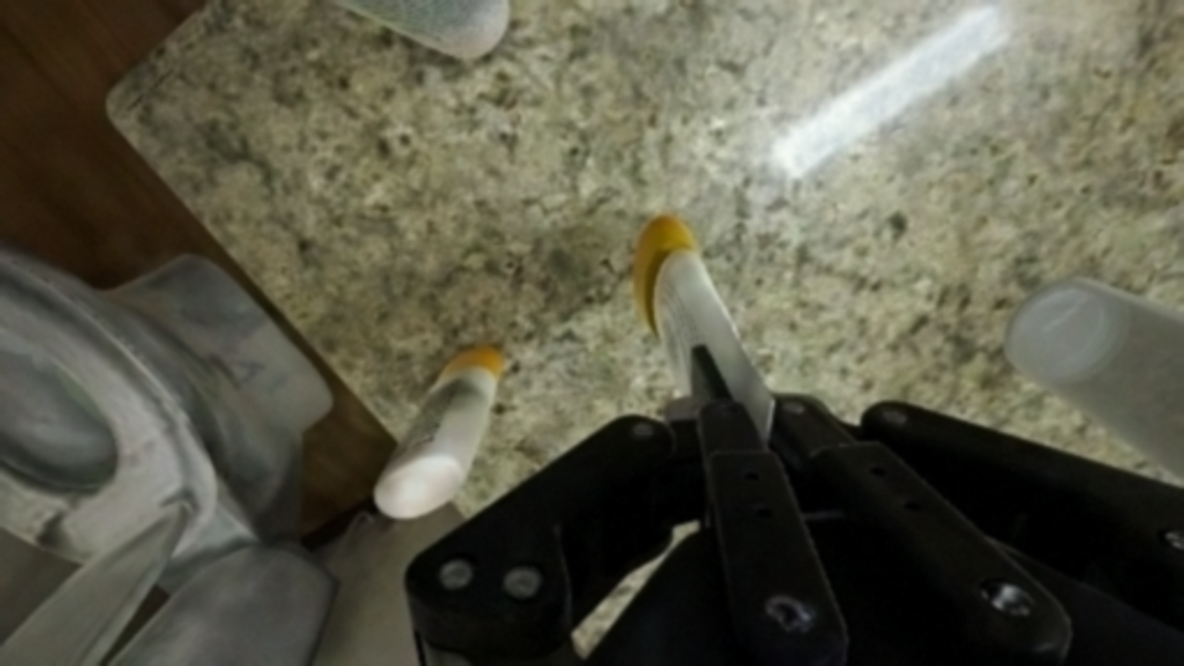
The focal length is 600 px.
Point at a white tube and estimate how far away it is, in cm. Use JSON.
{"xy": [447, 459], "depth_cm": 23.2}
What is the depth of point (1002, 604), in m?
0.07
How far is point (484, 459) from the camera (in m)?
0.36
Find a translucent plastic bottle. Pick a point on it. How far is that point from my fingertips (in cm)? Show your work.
Where the fingertips would meet: at (713, 377), depth ≈ 17.1 cm
Translucent plastic bottle: at (1097, 375), depth ≈ 26.7 cm
Forward = object depth - fingertip depth = 26.7 - 17.1 = 9.6 cm
Right of the fingertips ≈ 19.0 cm
Down from the fingertips ≈ 0.6 cm
Distance = √(forward² + right² + down²) = √(9.6² + 19.0² + 0.6²) = 21.3 cm
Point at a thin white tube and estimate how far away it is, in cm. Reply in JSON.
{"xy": [690, 297], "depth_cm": 19.0}
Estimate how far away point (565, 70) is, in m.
0.29
